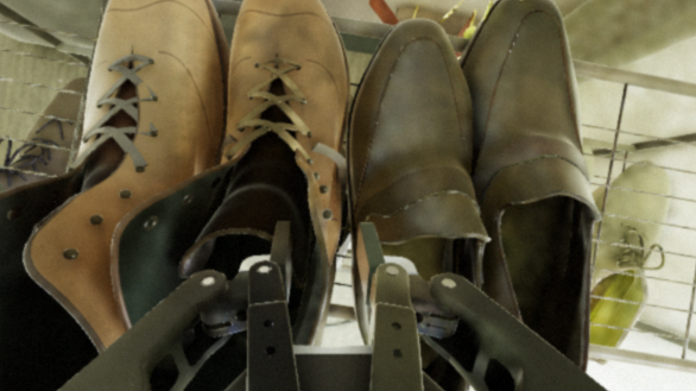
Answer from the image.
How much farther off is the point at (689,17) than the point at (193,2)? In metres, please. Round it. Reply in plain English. The point at (689,17) sits deeper in the scene than the point at (193,2), by 0.21m.
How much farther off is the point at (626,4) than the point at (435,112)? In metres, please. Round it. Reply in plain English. The point at (626,4) sits deeper in the scene than the point at (435,112), by 0.22m.
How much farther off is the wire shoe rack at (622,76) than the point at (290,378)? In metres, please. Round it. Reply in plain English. The wire shoe rack at (622,76) sits deeper in the scene than the point at (290,378), by 0.27m.
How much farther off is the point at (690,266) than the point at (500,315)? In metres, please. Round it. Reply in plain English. The point at (690,266) sits deeper in the scene than the point at (500,315), by 0.38m.
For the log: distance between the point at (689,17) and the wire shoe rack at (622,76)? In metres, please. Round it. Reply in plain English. As the crow flies, the point at (689,17) to the wire shoe rack at (622,76) is 0.21m.
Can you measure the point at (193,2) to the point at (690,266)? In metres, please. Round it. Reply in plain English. The estimated distance from the point at (690,266) to the point at (193,2) is 0.69m.
